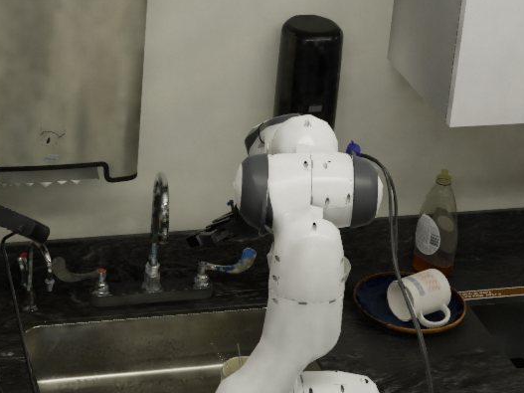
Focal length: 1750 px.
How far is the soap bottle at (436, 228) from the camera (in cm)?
362.5
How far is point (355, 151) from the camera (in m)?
2.652
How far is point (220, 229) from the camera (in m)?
3.137
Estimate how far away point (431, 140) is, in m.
3.554
